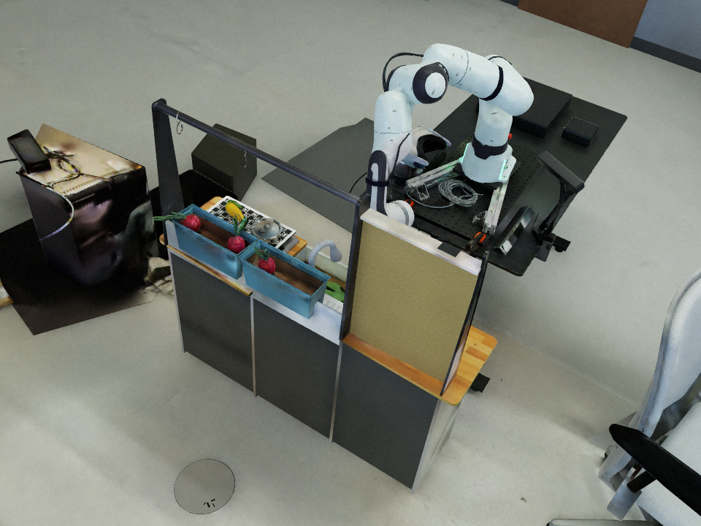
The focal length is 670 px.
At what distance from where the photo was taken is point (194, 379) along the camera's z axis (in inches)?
99.33

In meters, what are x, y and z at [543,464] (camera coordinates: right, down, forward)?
(0.697, 0.726, 2.374)

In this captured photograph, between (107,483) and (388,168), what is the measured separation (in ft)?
4.481

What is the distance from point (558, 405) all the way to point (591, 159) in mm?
959

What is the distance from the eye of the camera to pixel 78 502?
215.4 centimetres

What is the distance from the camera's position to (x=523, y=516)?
2226 mm

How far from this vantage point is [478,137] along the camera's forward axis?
217.5 cm

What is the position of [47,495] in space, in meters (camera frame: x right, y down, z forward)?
(-0.959, 0.736, 2.164)

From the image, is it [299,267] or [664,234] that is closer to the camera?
[299,267]

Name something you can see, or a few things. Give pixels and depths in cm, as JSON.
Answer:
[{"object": "computer tower", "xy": [85, 206], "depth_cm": 255.6}, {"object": "office chair", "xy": [675, 479], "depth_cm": 151.1}]

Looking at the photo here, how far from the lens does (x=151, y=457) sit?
7.491 ft

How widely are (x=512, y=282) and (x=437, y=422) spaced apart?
47.71 inches

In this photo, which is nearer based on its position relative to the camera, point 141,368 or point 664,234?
point 141,368

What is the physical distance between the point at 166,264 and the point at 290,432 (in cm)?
95.0

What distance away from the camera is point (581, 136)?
8.384ft

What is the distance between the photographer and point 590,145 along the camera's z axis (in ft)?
8.503

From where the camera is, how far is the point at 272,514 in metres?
2.170

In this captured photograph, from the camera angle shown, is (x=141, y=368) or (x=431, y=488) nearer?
(x=431, y=488)
